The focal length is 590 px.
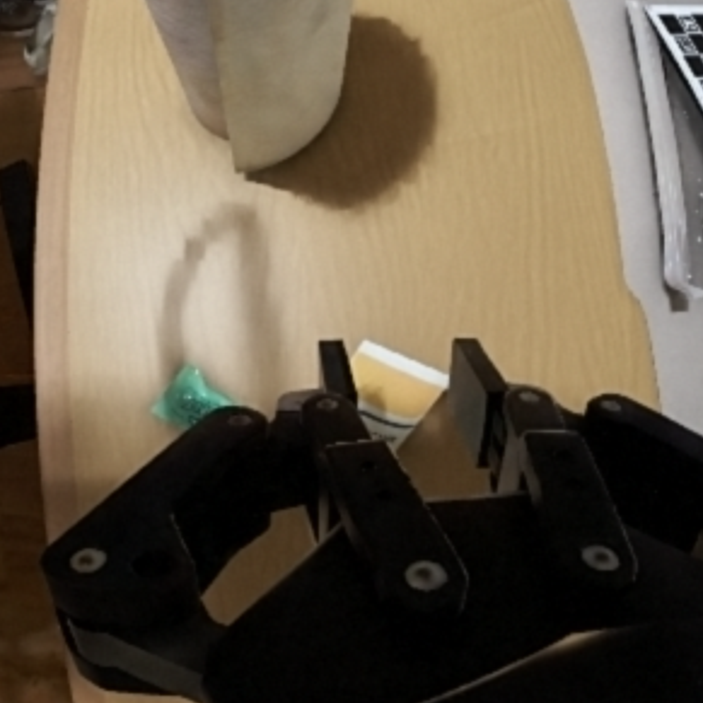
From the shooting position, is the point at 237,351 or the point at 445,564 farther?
the point at 237,351

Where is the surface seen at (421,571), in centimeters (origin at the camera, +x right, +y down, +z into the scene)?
(0.9, 2.8, 7.3)

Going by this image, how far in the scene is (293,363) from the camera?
0.347 m

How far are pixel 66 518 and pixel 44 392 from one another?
80 millimetres

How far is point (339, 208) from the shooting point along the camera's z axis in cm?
35.1

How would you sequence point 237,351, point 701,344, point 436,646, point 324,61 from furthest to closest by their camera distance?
point 701,344, point 237,351, point 324,61, point 436,646

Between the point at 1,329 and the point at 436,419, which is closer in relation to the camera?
the point at 436,419

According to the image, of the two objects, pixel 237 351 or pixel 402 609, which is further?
pixel 237 351

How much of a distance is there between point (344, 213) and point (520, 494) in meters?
0.273

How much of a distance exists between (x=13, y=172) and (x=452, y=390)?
108.2 centimetres

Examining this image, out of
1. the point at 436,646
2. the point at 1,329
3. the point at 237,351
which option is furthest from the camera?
the point at 1,329

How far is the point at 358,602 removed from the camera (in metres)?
0.077

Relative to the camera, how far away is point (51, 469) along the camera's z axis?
331mm

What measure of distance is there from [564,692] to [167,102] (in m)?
0.378

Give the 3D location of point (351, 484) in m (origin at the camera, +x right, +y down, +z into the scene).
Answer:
(0.000, 0.021, 0.093)

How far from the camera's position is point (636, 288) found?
1.214 feet

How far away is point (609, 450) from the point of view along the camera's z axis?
0.404 feet

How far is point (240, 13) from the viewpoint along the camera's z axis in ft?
0.572

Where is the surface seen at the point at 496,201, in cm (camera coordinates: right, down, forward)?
(9.3, -9.4, 36.2)

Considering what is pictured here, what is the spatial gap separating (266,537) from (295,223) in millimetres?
190

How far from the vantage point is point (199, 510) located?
0.100 m

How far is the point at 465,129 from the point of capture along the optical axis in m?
0.361

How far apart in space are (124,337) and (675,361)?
1.189ft
